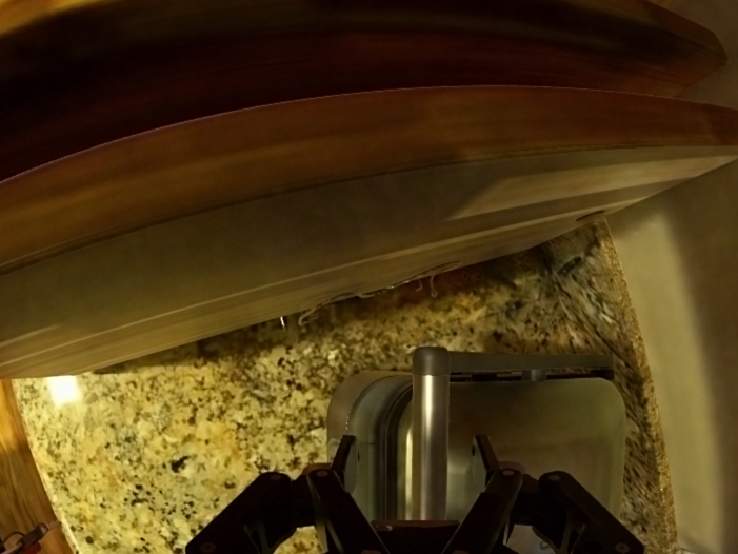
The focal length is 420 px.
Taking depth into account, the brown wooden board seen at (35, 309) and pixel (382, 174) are 5 inches apart.
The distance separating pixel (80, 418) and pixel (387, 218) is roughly 15 inches.
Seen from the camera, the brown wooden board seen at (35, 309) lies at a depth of 4 inches.
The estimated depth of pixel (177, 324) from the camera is 9 inches.
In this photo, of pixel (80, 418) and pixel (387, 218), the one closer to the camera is pixel (387, 218).
